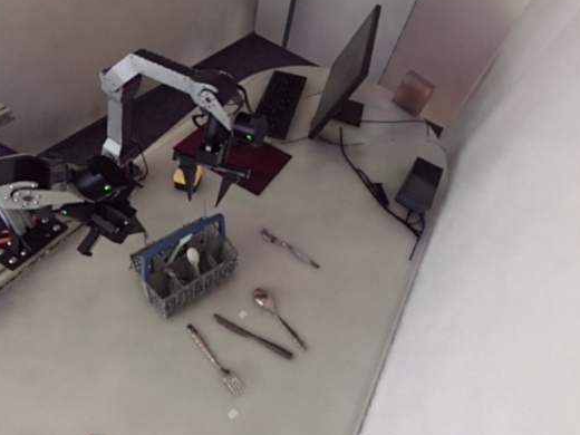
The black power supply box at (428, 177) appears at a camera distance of 1382mm.
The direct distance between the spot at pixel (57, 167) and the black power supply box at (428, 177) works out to 1208mm.
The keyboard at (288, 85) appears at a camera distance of 1604mm.
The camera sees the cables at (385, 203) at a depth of 1300mm.
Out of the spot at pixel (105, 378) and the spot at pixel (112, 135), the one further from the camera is the spot at pixel (112, 135).
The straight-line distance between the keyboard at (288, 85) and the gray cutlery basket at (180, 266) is 1026mm.
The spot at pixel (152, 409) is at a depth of 783mm.
